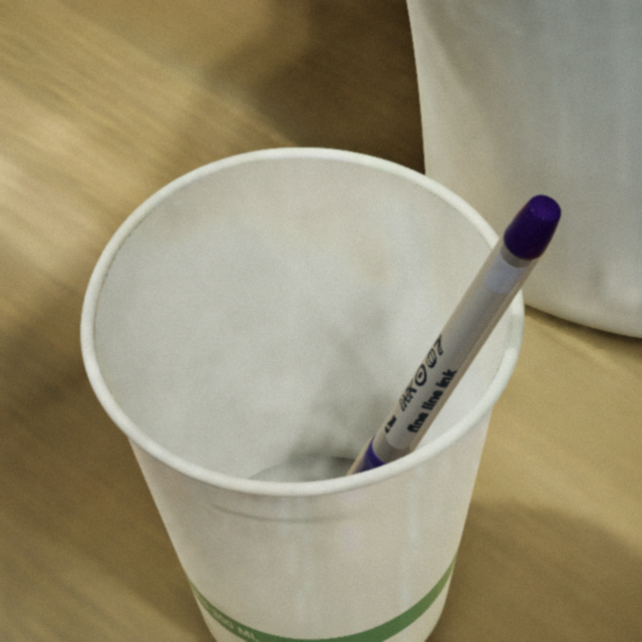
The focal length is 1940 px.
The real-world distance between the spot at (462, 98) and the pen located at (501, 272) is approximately 11.1 cm.
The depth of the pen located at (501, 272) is 37.0 cm.
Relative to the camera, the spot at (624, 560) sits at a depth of 47.6 cm.
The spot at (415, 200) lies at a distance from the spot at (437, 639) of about 11.4 cm.
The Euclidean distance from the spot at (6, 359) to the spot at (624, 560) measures 17.3 cm.
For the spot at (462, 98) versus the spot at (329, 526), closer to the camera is the spot at (329, 526).
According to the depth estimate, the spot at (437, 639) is 46.5 cm from the camera.
